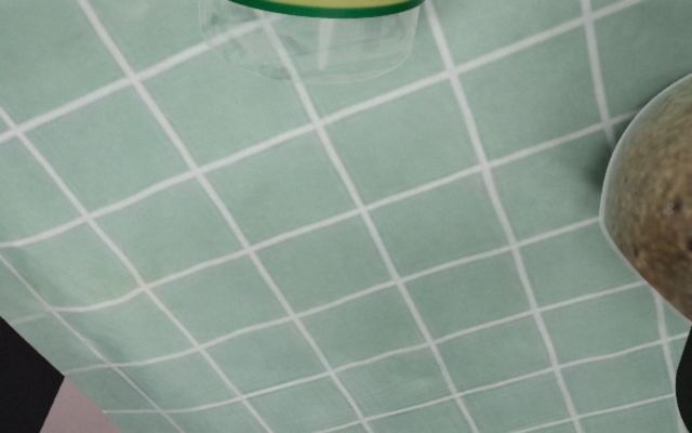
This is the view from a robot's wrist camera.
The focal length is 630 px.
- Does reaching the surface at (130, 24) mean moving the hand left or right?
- My answer: left.
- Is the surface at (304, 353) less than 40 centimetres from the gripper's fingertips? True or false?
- True
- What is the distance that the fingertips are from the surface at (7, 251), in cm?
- I estimate 21.3 centimetres.
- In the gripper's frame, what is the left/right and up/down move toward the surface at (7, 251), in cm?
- Move 13.0 centimetres to the left and 8.4 centimetres down.
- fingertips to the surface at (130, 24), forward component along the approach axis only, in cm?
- Estimated 13.3 centimetres.
